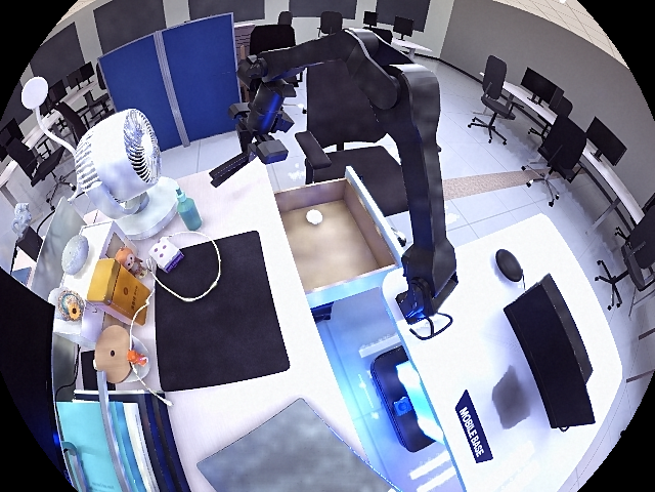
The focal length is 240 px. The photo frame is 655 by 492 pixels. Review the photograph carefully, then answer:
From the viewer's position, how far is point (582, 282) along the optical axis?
492mm

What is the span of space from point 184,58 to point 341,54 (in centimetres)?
201.9

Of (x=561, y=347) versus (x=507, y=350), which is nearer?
(x=561, y=347)

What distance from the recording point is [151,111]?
1490mm

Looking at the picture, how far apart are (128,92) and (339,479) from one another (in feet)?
8.382

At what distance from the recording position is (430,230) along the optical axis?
0.285 m

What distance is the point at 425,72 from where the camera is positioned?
196 millimetres

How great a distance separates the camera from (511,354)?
38.0 centimetres

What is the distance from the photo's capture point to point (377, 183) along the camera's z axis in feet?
3.483

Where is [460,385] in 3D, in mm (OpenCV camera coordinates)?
(247, 261, 350)

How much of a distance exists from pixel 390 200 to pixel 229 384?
910 millimetres

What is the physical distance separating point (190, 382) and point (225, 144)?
7.017 feet

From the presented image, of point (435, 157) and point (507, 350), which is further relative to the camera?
point (507, 350)

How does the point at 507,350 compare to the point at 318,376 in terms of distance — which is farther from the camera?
the point at 507,350

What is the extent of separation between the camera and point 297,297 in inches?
17.18

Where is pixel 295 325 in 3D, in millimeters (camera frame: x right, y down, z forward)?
(-57, 140, 407)

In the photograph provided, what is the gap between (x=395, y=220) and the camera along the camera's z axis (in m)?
1.557
